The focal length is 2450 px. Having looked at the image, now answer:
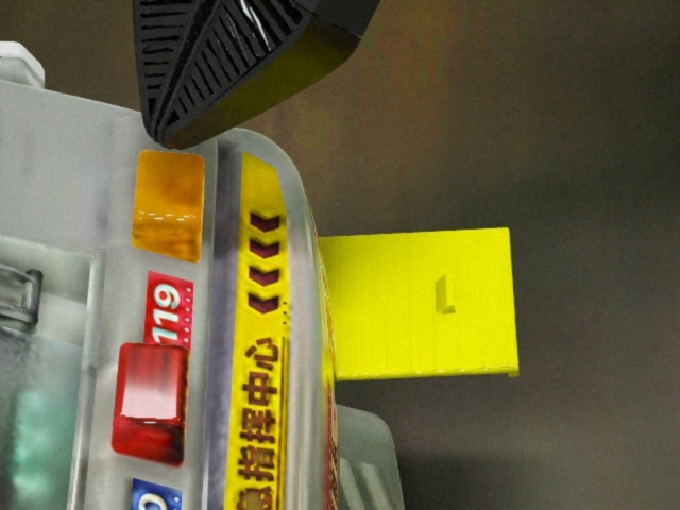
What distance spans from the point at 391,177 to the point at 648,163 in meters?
0.093

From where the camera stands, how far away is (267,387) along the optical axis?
62.1 cm

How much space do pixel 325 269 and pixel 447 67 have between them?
24.3 centimetres

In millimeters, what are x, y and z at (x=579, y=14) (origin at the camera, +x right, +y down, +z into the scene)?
(92, -92, 937)

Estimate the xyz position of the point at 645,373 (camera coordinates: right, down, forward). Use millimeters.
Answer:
(100, 39, 804)

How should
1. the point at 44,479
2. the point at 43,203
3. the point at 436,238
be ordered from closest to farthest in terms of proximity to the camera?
the point at 44,479, the point at 43,203, the point at 436,238

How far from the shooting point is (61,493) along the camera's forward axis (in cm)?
60.3

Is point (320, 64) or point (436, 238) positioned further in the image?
point (436, 238)

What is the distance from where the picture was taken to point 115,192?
657 mm

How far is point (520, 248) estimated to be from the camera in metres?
0.846

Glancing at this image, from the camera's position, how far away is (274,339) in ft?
2.076

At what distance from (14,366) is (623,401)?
0.245m

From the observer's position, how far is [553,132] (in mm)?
889

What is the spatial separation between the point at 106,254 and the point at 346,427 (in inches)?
5.93

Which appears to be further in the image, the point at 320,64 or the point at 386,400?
the point at 386,400

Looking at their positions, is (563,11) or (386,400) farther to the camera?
(563,11)

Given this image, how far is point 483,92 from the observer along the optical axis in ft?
2.967

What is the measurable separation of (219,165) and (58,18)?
0.269 metres

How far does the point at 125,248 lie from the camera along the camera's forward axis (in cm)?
64.1

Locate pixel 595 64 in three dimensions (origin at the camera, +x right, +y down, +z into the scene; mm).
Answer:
(96, -71, 916)

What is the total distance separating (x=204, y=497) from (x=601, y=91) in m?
0.354

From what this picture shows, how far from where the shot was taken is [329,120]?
2.930 feet

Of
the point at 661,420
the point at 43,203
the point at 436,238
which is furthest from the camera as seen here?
the point at 661,420
